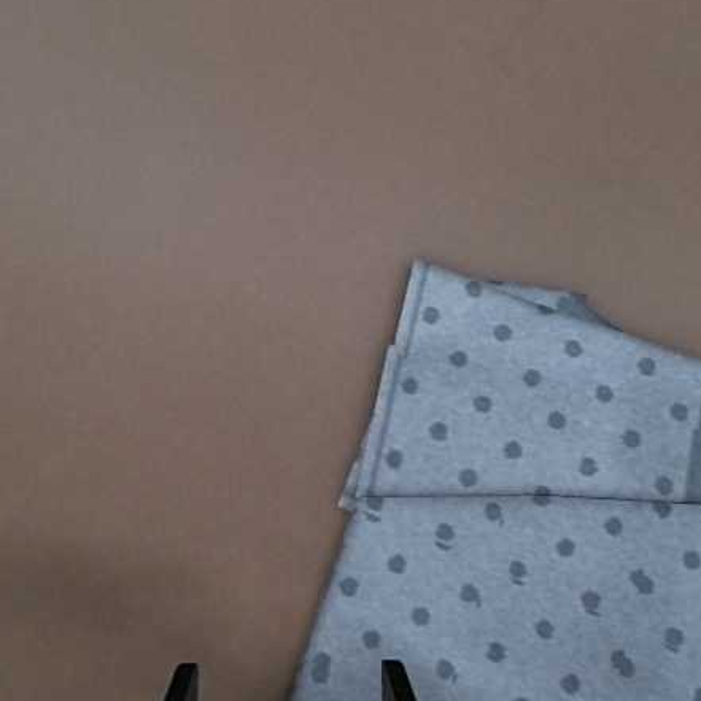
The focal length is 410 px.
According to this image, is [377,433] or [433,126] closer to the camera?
[377,433]

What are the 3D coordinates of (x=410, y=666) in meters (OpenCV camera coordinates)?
(0.023, 0.146, 0.208)

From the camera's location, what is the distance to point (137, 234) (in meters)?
0.206

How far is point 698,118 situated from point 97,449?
367mm

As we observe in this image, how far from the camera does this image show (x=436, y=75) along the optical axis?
0.765 ft

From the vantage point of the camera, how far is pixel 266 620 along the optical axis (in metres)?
0.204

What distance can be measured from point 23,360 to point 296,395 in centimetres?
14.6

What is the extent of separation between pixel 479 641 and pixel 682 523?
4.42 inches

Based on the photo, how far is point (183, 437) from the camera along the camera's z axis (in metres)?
0.203

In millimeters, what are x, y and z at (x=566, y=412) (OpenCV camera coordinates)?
(99, 28, 220)

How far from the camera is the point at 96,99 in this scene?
0.678 ft

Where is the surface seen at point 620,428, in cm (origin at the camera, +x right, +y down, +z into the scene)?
(12.4, 3.5, 22.3)

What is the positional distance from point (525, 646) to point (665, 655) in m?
0.064

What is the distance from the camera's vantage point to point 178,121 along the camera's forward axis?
212mm

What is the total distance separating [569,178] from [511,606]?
21.9 centimetres

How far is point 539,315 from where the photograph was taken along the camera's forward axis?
0.726 ft

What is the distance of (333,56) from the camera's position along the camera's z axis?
226mm

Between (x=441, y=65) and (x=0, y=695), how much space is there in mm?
398

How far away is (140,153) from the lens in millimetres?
208
